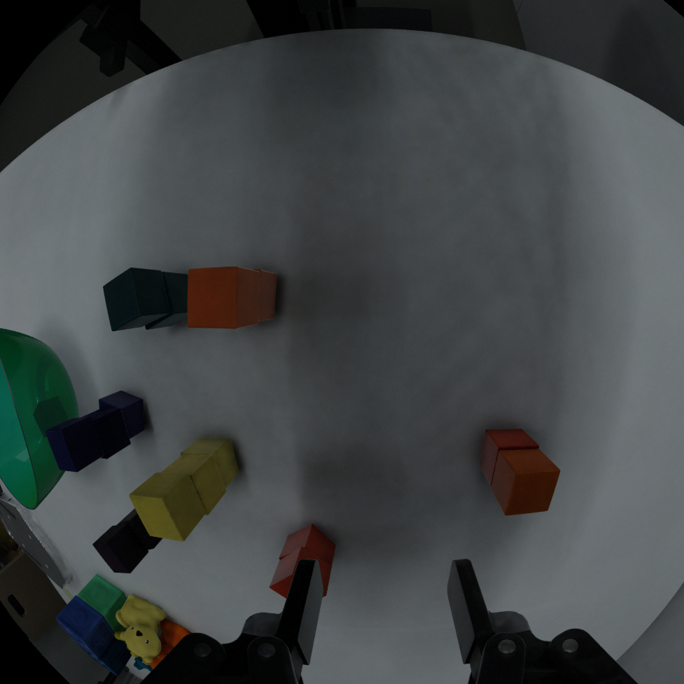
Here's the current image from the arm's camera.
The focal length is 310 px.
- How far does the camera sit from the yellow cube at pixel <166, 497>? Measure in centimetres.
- Around 11.6 cm.
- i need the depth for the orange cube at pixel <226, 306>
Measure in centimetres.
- Around 12.4 cm.
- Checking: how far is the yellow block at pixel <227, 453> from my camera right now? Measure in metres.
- Around 0.180 m.
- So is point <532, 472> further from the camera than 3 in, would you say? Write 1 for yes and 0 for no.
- 1
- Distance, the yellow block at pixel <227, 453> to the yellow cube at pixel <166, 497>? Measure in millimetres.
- Around 65 mm.
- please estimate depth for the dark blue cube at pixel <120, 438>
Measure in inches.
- Around 6.4 in.
